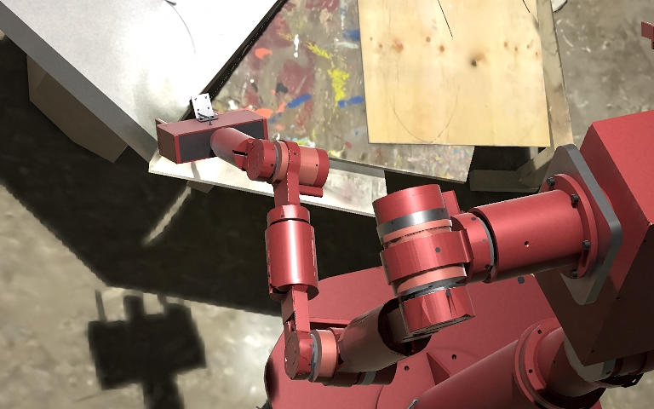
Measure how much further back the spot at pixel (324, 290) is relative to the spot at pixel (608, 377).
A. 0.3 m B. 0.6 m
B.
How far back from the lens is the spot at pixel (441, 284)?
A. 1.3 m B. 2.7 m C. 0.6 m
B.
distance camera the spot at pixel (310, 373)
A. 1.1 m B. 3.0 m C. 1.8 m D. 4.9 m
B.
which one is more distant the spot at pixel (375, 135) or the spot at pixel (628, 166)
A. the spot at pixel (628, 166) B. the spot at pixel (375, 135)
B.
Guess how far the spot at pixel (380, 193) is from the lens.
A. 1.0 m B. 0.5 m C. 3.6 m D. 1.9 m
C.
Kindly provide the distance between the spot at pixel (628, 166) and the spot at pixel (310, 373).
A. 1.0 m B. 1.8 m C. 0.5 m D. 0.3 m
C.
